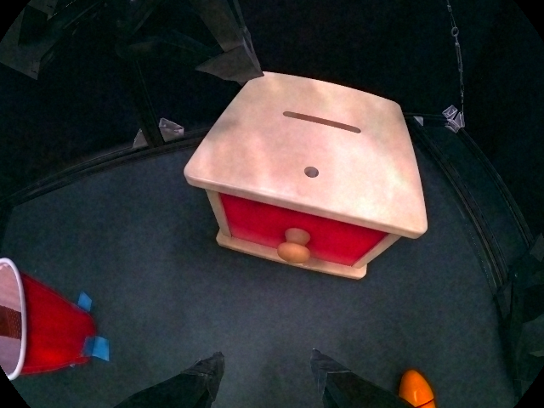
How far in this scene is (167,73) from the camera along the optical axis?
20.3 centimetres

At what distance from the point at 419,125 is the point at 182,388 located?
0.46 m

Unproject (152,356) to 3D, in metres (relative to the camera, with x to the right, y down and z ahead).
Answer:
(-0.111, 0.142, 0.147)

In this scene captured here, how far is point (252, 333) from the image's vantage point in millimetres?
168

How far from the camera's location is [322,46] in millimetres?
219

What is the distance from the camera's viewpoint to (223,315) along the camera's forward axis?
0.18m

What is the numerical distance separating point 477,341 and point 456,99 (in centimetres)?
47.5

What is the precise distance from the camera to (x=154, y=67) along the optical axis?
19.0 centimetres

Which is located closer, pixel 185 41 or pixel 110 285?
pixel 185 41

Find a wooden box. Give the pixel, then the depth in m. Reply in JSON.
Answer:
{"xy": [304, 185], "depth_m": 0.117}

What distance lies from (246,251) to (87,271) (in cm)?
19.7

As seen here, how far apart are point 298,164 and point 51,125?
1.124ft

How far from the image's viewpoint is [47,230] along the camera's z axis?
0.20 m

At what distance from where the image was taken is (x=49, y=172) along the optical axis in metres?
0.24

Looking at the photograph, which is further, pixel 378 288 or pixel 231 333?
pixel 378 288

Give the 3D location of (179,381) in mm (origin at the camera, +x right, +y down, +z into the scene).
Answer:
(-40, 78, 67)

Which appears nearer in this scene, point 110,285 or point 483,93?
point 110,285

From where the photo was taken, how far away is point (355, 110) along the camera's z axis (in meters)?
0.16
